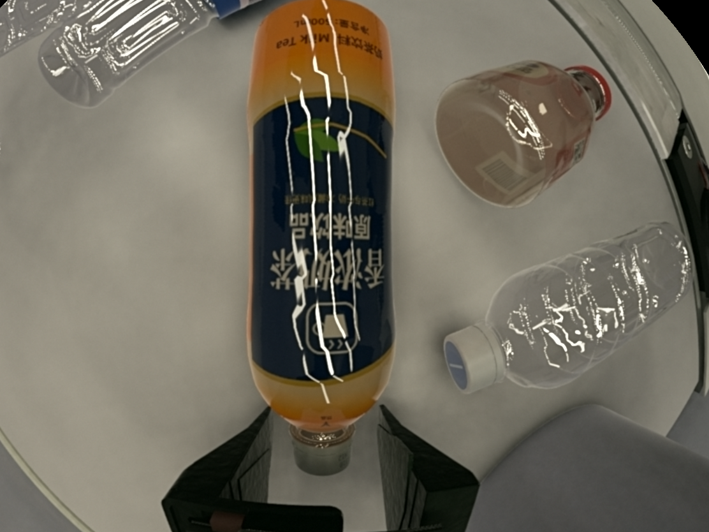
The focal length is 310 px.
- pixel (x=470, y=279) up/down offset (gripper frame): up: 8 centimetres
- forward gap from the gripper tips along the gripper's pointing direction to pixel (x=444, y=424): 2 centimetres
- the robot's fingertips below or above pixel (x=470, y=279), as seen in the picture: below
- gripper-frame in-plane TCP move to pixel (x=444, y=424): right: 8 centimetres and down: 1 centimetre
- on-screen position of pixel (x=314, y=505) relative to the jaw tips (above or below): below
